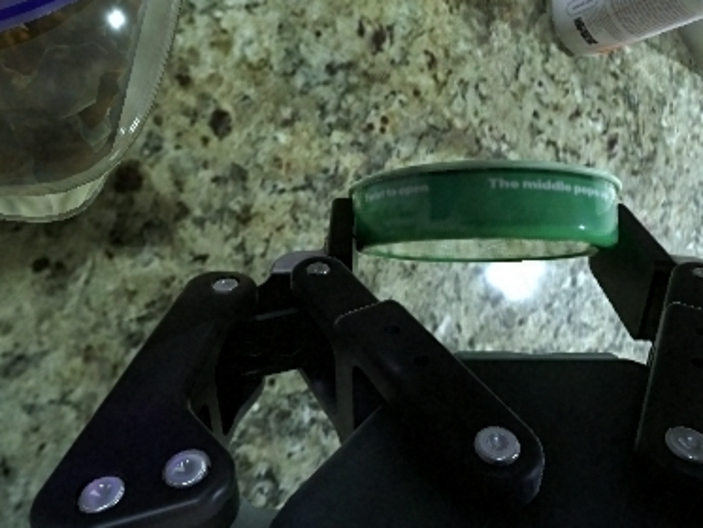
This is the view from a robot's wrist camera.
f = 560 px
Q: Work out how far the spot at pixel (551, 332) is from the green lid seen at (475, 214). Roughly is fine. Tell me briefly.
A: Estimated: 22 centimeters.
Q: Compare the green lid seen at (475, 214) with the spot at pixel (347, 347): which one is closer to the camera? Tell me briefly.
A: I'd say the spot at pixel (347, 347).
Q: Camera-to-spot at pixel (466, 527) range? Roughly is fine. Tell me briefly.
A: Looks like 7 centimeters.
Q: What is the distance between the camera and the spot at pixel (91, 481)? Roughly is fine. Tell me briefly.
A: 8 centimeters.
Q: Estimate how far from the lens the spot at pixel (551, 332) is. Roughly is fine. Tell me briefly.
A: About 31 centimeters from the camera.
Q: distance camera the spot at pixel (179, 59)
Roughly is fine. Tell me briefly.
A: 22 centimeters.
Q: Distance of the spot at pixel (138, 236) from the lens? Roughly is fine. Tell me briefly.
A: 22 centimeters or so.
